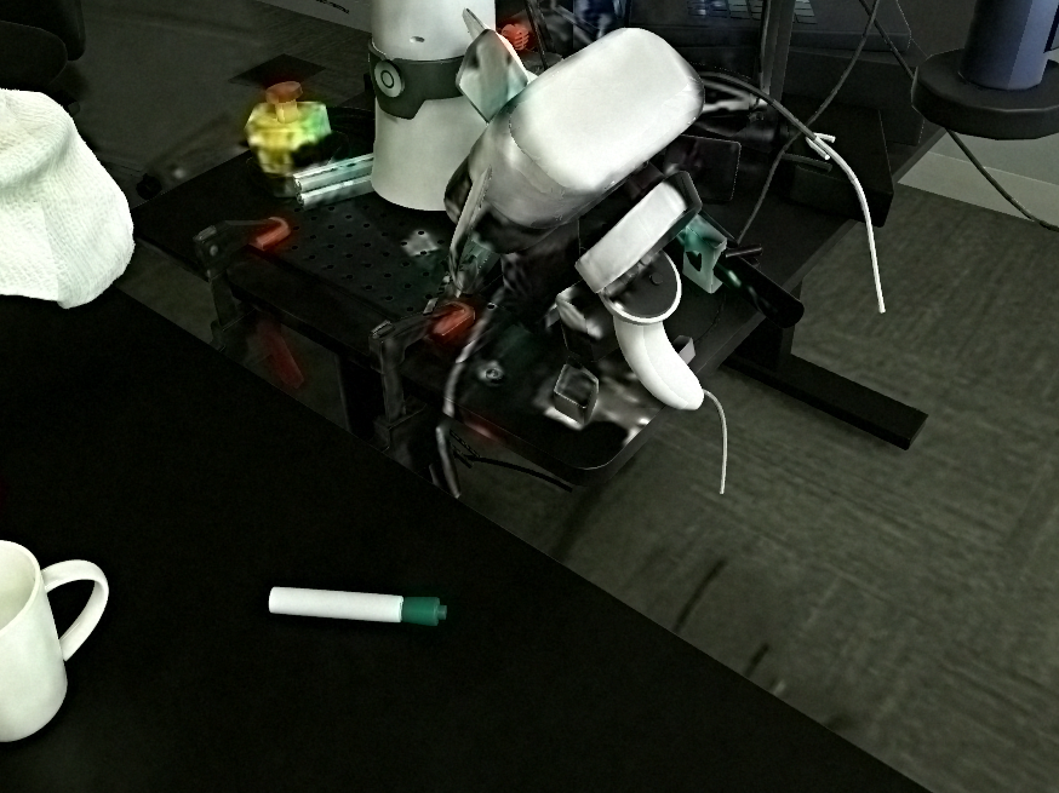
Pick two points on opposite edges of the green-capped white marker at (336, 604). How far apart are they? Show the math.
Real size ≈ 9.2 cm
Edge pixels: (269, 599), (401, 609)
Size in pixels = √((401 − 269)² + (609 − 599)²) = 132 px
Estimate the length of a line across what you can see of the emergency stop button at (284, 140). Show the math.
Real size ≈ 10.4 cm
Edge pixels: (248, 167), (326, 110)
Size in pixels = √((326 − 248)² + (167 − 110)²) = 97 px
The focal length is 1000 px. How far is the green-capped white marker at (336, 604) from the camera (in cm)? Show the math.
Depth = focal length × real size ÷ size in pixels = 1000 × 9.2 ÷ 132 = 69.7 cm
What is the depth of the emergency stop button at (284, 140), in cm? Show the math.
Depth = focal length × real size ÷ size in pixels = 1000 × 10.4 ÷ 97 = 107.2 cm
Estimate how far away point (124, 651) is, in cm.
67.3
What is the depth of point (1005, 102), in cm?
22.6
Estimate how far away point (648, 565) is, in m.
1.594
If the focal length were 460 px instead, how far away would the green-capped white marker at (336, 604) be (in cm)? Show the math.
Depth = focal length × real size ÷ size in pixels = 460 × 9.2 ÷ 132 = 32.1 cm
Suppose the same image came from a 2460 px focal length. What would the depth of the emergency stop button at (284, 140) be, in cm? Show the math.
Depth = focal length × real size ÷ size in pixels = 2460 × 10.4 ÷ 97 = 263.8 cm
